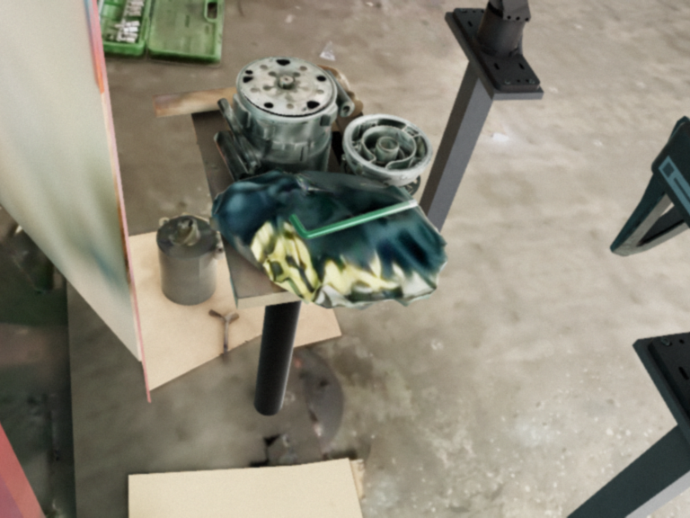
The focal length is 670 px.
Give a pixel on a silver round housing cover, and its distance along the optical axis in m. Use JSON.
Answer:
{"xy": [384, 142], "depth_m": 0.817}

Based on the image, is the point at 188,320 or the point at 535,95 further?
the point at 188,320

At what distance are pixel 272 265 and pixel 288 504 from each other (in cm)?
57.2

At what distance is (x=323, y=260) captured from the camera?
685 mm

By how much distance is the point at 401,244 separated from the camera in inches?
27.57

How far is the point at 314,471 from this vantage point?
45.25 inches

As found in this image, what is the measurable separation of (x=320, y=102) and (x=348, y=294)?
20.3cm

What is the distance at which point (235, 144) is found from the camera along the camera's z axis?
29.55 inches

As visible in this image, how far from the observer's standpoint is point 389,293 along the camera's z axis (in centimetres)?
70.1

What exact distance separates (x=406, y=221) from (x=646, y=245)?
0.35 meters

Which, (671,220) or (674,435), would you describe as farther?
(674,435)

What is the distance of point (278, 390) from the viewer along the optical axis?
3.742 feet

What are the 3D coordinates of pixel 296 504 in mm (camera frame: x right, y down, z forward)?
(-79, 404, 1108)

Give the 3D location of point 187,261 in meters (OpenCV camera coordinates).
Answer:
(-0.287, 0.004, 1.222)

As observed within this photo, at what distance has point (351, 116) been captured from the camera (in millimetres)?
878

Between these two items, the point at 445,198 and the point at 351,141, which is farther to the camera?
the point at 445,198

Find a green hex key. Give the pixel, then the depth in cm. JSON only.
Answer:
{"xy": [367, 217], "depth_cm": 68.1}

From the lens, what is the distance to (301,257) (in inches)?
27.17

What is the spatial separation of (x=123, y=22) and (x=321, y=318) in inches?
41.83
